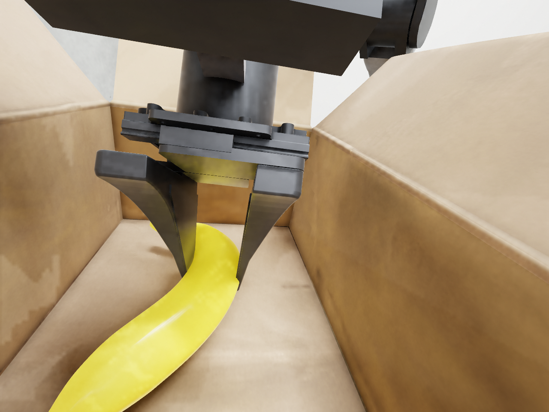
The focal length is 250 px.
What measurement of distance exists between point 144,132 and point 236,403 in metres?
0.150

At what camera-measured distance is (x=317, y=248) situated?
9.28 inches

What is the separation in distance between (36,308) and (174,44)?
0.186 m

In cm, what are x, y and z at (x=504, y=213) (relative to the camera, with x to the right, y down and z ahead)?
(8.3, 0.3, 8.9)

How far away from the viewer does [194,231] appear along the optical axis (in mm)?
188

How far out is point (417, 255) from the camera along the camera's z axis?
119 mm

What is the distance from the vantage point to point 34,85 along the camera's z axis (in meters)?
0.158

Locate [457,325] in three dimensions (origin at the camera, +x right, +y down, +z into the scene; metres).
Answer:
(0.072, 0.047, 0.097)

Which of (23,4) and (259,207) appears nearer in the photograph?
(259,207)

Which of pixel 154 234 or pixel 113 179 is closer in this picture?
pixel 113 179

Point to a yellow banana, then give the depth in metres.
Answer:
[115, 373], 0.107 metres

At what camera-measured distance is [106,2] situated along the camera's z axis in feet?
0.206

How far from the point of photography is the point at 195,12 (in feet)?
0.206

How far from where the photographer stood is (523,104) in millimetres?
110

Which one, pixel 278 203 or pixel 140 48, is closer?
pixel 278 203

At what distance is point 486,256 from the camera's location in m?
0.089

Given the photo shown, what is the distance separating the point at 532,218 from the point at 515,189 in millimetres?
14

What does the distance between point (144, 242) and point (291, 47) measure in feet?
0.801
